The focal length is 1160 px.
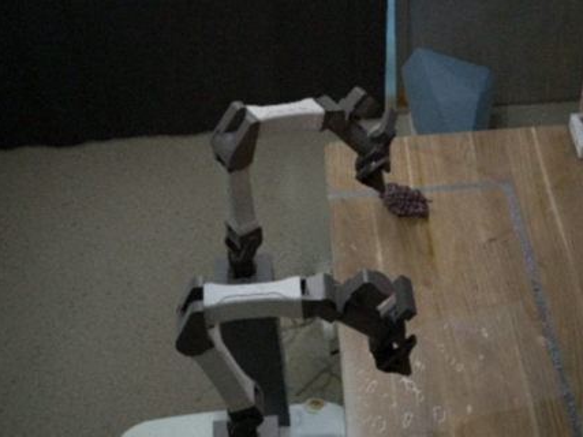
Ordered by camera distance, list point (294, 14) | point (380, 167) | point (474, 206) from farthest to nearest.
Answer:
1. point (294, 14)
2. point (474, 206)
3. point (380, 167)

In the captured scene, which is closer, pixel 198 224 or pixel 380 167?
pixel 380 167

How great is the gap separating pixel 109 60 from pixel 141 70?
0.398 feet

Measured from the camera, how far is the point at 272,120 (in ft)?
8.37

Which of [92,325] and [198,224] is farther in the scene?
[198,224]

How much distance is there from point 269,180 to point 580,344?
1.96 m

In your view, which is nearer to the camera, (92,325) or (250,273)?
(250,273)

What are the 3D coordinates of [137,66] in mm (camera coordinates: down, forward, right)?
(-567, 4337, -574)

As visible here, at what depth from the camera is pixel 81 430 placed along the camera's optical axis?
3.58 meters

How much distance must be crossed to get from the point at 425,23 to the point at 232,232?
6.104ft

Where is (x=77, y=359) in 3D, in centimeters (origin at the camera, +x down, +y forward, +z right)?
(45.9, 378.6, -69.6)

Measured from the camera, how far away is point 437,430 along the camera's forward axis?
243.8 centimetres

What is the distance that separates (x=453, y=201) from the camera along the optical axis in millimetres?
2951

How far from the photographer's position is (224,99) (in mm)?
4453

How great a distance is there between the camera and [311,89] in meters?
4.43

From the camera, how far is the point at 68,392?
3690 mm

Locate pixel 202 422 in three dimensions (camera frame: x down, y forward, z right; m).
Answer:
(0.552, 3.151, -0.240)

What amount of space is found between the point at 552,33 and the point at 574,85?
274mm

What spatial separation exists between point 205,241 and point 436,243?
1456 mm

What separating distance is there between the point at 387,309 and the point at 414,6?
2.29 meters

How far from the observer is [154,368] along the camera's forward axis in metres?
3.74

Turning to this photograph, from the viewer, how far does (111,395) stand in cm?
366.9

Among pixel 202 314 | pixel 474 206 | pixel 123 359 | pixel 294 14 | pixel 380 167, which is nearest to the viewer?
pixel 202 314
